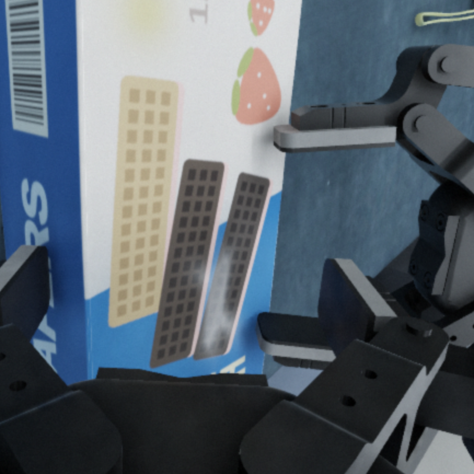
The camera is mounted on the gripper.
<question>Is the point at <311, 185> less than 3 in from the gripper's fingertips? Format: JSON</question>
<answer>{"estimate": false}</answer>
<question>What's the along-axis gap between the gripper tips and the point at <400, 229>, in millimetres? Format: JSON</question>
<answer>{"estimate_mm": 284}</answer>
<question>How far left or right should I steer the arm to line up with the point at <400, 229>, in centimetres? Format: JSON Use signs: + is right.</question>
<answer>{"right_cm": 19.8}</answer>
